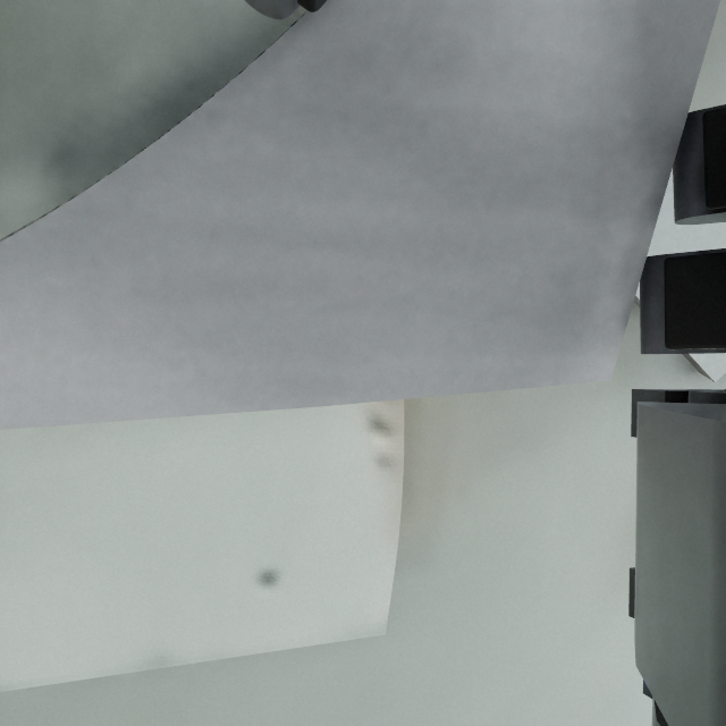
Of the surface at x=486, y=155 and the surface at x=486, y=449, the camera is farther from the surface at x=486, y=449.
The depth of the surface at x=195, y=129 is 12.6 centimeters.
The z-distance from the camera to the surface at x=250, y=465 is 21.3 centimeters.
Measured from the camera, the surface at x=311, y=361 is 14.7 centimeters away.
